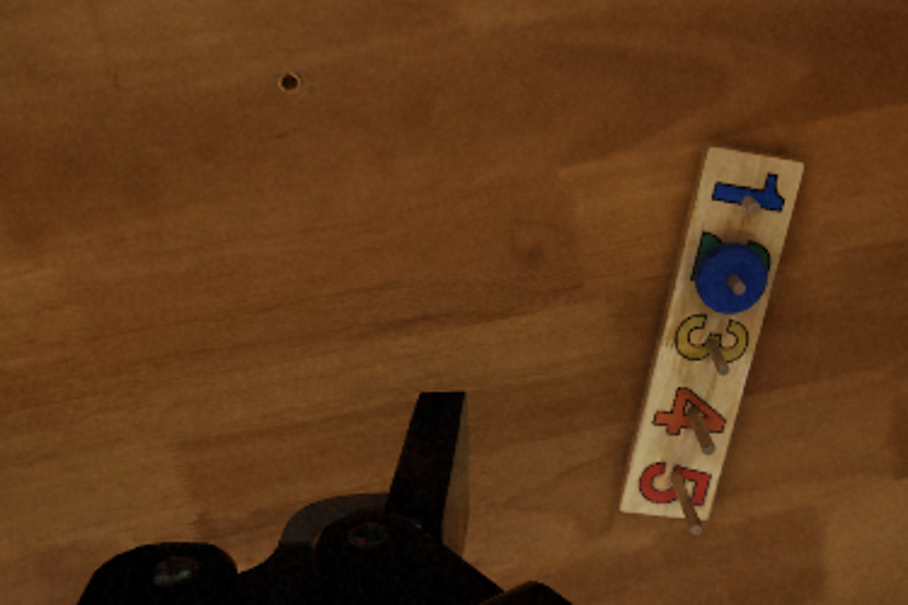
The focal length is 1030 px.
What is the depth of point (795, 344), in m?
0.581
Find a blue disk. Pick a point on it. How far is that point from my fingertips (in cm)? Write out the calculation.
Where the fingertips would meet: pixel (727, 419), depth ≈ 16.8 cm
Blue disk: pixel (713, 279), depth ≈ 53.8 cm
Forward = object depth − fingertip depth = 53.8 − 16.8 = 37.0 cm
Right of the fingertips ≈ 4.9 cm
Down from the fingertips ≈ -0.1 cm
Distance = √(forward² + right² + down²) = √(37.0² + 4.9² + (-0.1)²) = 37.3 cm
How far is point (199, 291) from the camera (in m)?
0.523
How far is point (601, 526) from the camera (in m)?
0.597
